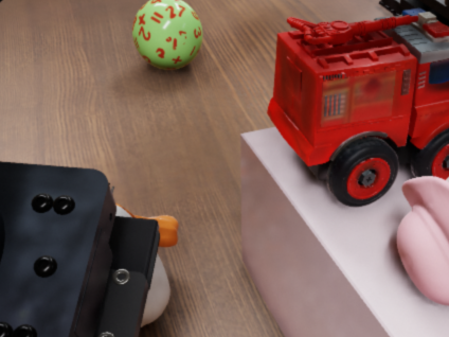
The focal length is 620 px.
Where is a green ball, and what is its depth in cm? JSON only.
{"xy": [158, 40], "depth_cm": 55.9}
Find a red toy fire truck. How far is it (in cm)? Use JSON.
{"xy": [341, 92], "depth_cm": 24.8}
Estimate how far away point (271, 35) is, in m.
0.667
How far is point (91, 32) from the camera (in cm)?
67.4
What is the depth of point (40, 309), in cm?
15.3
